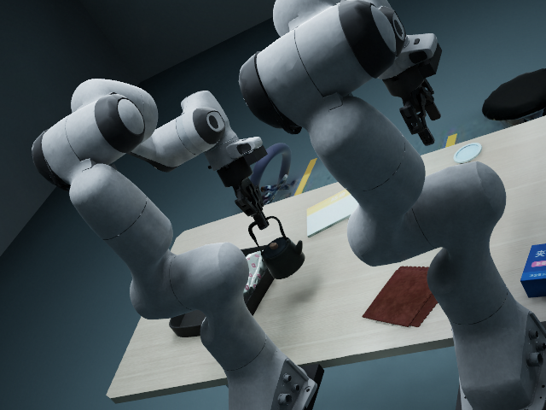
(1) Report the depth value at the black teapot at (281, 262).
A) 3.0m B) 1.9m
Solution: B)
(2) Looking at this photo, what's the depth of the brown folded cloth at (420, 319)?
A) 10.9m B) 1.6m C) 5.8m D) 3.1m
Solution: B)
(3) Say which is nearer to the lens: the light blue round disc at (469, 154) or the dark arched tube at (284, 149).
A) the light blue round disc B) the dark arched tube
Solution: A)
